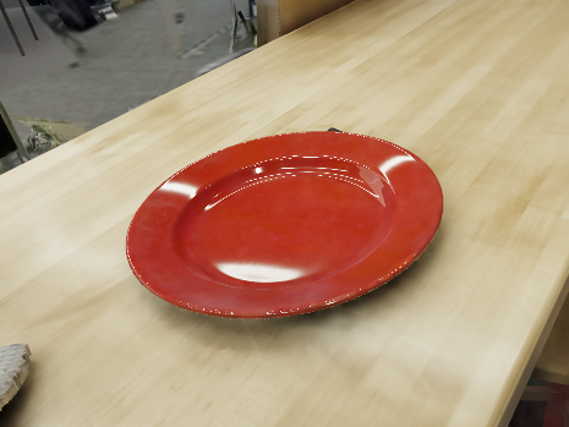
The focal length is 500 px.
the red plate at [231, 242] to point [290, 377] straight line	14.5 cm
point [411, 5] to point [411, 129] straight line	54.5 cm
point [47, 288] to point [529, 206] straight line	39.8 cm
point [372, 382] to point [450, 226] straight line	15.9 cm
